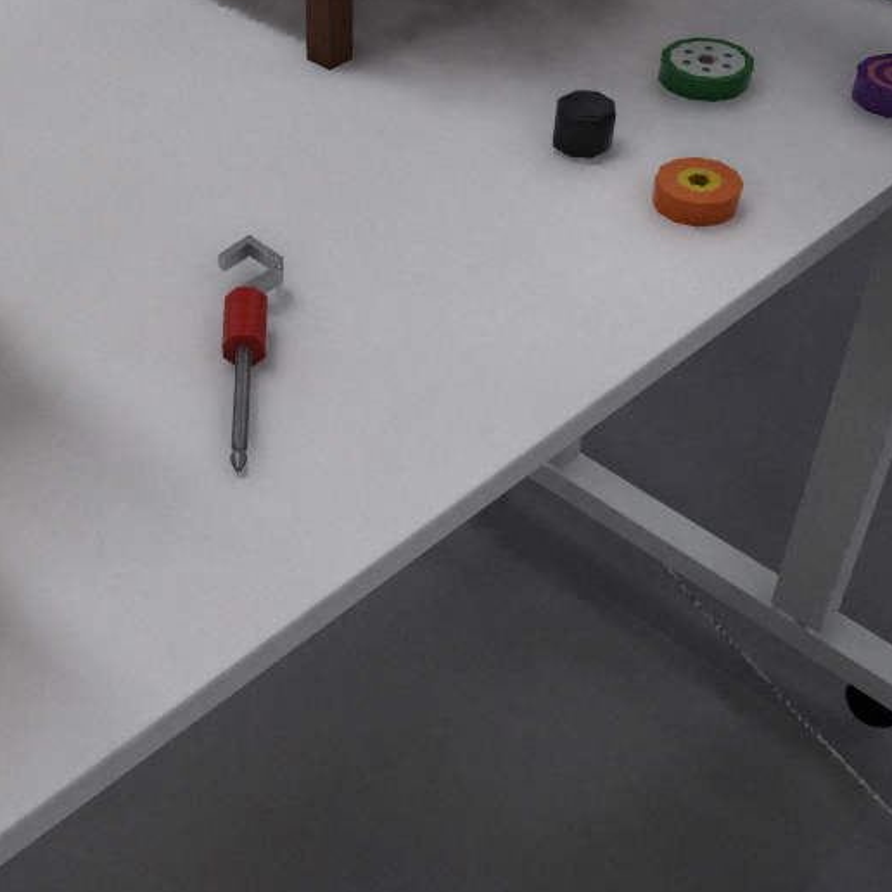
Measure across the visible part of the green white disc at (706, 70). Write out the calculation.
True span ≈ 3.6 cm
Edges: (659, 70), (753, 70)
Span in the image = 753 − 659 = 94 px
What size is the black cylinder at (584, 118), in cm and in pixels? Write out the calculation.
True span ≈ 2.6 cm
Edges: (584, 90), (584, 159)
Span in the image = 159 − 90 = 69 px
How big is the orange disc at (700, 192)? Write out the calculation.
True span ≈ 3.0 cm
Edges: (653, 183), (739, 200)
Span in the image = √((739 − 653)² + (200 − 183)²) = 88 px
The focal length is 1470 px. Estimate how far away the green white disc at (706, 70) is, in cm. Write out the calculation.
Distance = focal length × true span ÷ span in the image = 1470 × 3.6 ÷ 94 = 56.3 cm
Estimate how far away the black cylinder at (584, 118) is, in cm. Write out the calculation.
Distance = focal length × true span ÷ span in the image = 1470 × 2.6 ÷ 69 = 55.4 cm
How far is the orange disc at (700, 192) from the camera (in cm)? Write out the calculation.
Distance = focal length × true span ÷ span in the image = 1470 × 3.0 ÷ 88 = 50.1 cm
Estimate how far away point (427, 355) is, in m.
0.477
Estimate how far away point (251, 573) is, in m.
0.410
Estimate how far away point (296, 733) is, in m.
1.337
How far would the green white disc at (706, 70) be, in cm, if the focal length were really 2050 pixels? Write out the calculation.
Distance = focal length × true span ÷ span in the image = 2050 × 3.6 ÷ 94 = 78.5 cm
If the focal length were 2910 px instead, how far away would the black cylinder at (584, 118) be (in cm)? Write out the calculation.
Distance = focal length × true span ÷ span in the image = 2910 × 2.6 ÷ 69 = 109.7 cm
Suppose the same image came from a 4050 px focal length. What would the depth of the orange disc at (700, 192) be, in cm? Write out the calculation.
Distance = focal length × true span ÷ span in the image = 4050 × 3.0 ÷ 88 = 138.1 cm
